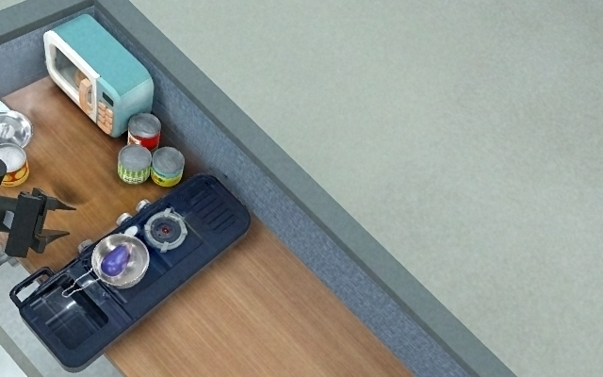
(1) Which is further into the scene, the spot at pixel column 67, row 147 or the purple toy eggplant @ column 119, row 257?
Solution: the spot at pixel column 67, row 147
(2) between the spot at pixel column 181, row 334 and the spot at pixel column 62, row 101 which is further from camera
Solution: the spot at pixel column 62, row 101
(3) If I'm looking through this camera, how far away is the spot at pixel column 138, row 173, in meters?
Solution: approx. 1.19 metres
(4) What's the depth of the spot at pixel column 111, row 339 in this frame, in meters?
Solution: approx. 1.02 metres
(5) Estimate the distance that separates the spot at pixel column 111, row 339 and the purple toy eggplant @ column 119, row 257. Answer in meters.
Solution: approx. 0.14 metres
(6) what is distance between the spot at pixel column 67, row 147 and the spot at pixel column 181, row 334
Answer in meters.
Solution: approx. 0.45 metres
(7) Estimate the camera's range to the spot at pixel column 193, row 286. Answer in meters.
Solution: approx. 1.15 metres
